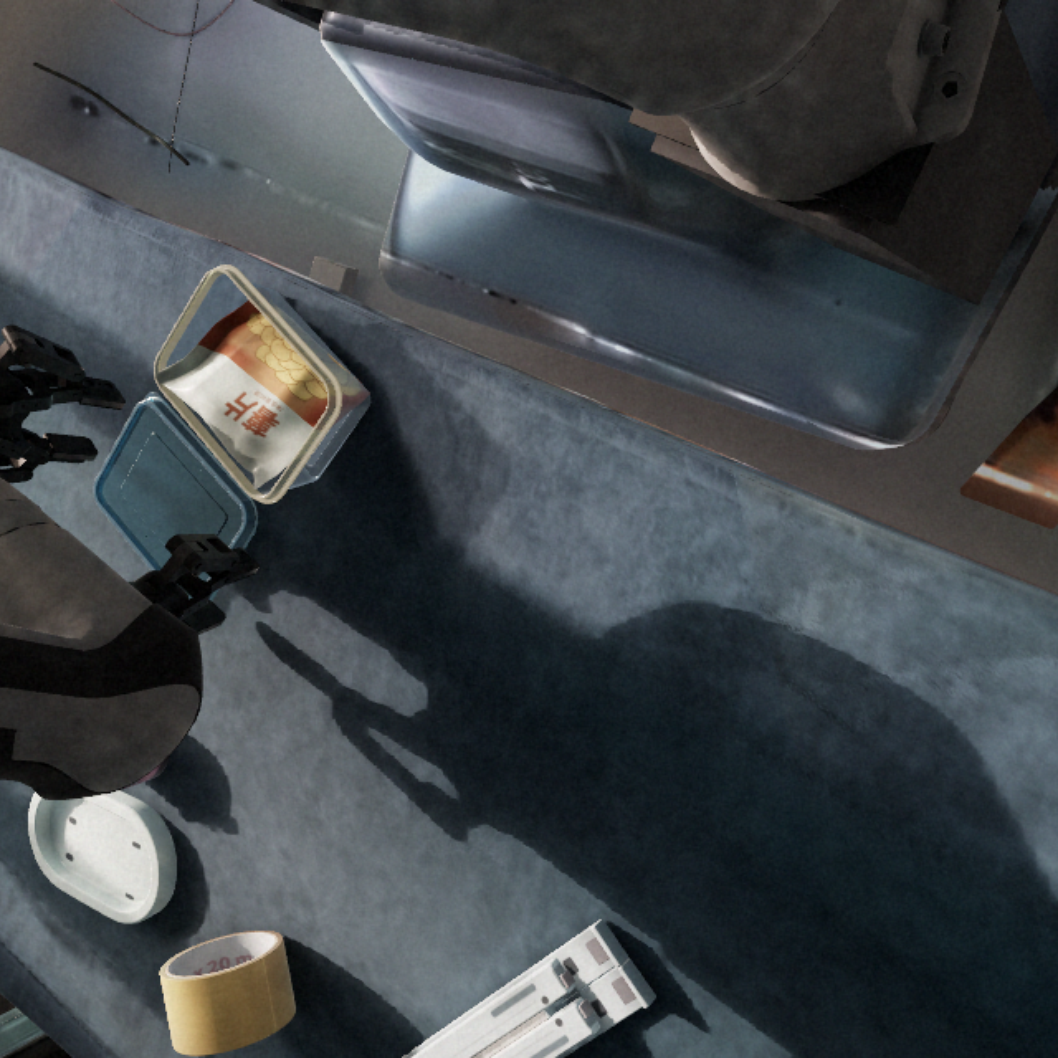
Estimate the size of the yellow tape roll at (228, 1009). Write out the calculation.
True size ≈ 8.8 cm
Edge pixels: (165, 1004), (290, 981)
Apparent size = √((290 - 165)² + (1004 - 981)²) = 127 px
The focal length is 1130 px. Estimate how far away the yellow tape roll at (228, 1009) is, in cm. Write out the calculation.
Distance from the camera = focal length × true size / apparent size = 1130 × 8.8 / 127 = 78.3 cm
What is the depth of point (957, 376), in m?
1.123
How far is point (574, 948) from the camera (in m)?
0.730
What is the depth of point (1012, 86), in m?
0.724
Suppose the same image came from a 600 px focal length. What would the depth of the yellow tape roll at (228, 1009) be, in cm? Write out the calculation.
Distance from the camera = focal length × true size / apparent size = 600 × 8.8 / 127 = 41.6 cm
